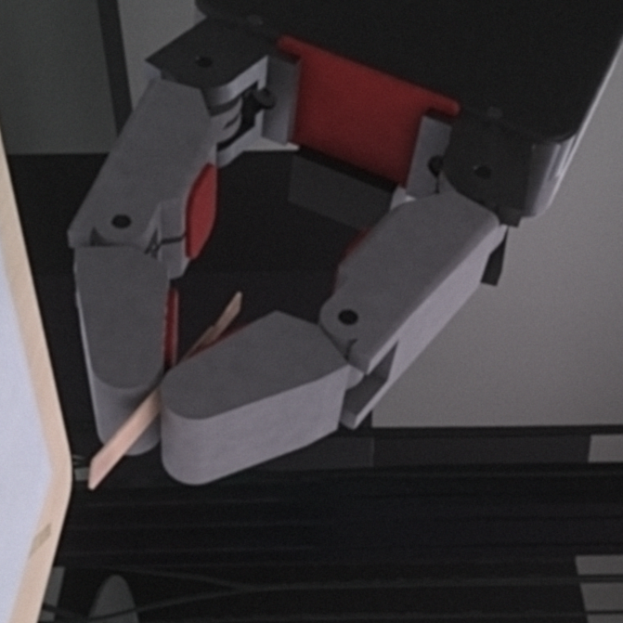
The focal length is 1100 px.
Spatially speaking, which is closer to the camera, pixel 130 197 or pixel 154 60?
pixel 130 197

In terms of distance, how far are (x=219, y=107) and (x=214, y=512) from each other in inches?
43.48

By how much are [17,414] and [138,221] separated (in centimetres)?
33.2

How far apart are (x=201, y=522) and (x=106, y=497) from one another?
0.132 metres

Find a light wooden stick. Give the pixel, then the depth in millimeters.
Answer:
[154, 407], 300 millimeters

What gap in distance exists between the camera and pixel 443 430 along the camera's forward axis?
4.856 ft

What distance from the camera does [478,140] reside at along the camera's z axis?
366 millimetres

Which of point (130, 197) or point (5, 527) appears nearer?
point (130, 197)

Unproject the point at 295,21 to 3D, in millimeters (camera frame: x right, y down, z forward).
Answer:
(-5, -101, 391)

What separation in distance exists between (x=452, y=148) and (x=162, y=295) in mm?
112

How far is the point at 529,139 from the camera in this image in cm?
36.8

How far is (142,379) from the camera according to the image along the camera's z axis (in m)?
0.296

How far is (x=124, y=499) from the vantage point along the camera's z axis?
1.450 m

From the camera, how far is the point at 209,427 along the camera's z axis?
29.4 cm

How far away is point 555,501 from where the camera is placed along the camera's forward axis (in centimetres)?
142.3

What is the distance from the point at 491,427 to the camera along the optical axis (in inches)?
58.24

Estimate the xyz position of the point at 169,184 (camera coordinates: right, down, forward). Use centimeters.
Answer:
(-4.3, -3.8, 33.9)

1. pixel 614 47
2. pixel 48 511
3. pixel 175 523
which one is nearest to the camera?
pixel 614 47
